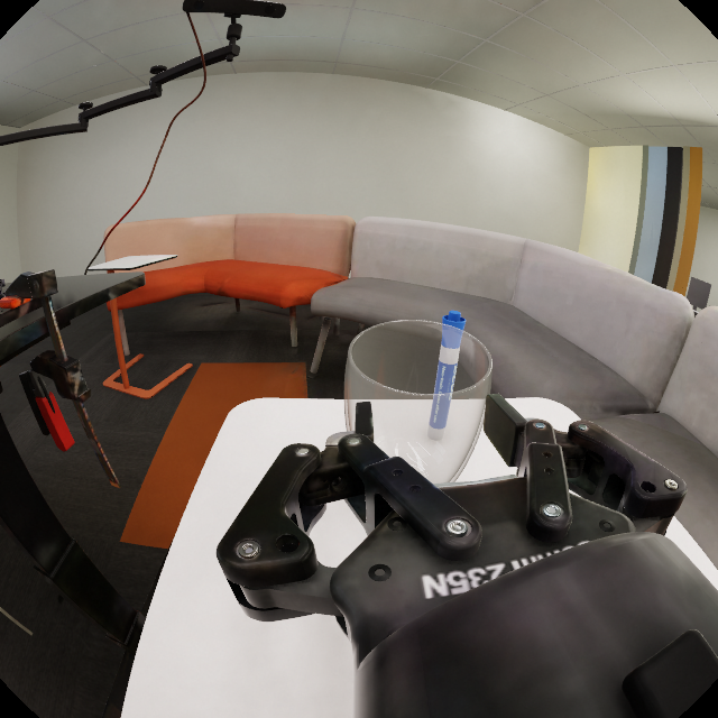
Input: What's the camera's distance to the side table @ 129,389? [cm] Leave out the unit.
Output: 139.7
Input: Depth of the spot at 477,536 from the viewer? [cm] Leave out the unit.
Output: 6.4
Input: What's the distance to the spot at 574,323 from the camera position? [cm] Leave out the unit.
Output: 126.3
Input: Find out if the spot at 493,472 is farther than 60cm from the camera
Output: no
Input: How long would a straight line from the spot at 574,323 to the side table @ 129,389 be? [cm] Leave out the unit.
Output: 215.9
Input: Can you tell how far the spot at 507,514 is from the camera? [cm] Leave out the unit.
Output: 7.6
